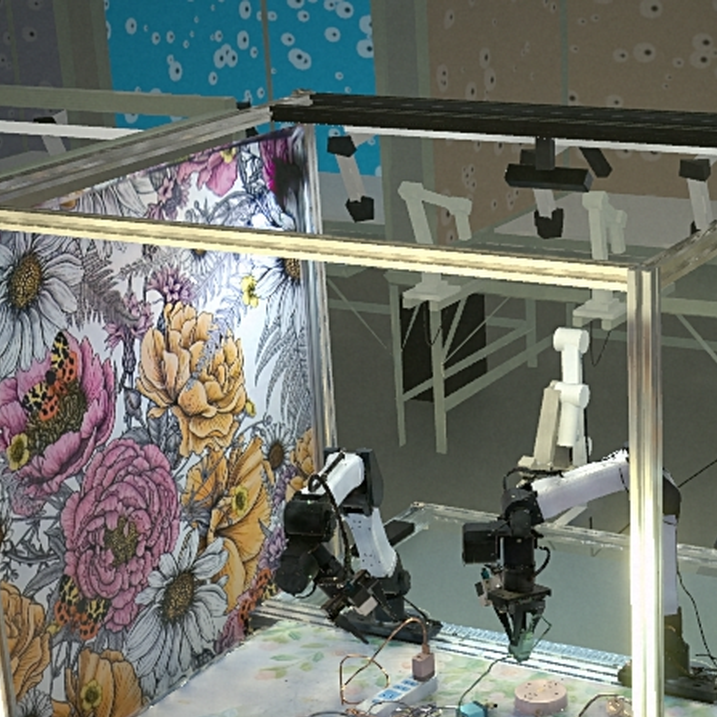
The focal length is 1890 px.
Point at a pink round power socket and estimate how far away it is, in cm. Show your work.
Position in the image: (534, 701)
Endpoints: (515, 697), (567, 697)
Size in pixels = 567 - 515 = 52 px
Actual size ≈ 9.4 cm
Distance from the camera = focal length * actual size / size in pixels = 1890 * 9.4 / 52 = 341.7 cm
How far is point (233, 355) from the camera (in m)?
3.71
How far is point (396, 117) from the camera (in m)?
3.52
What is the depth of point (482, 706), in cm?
339.0
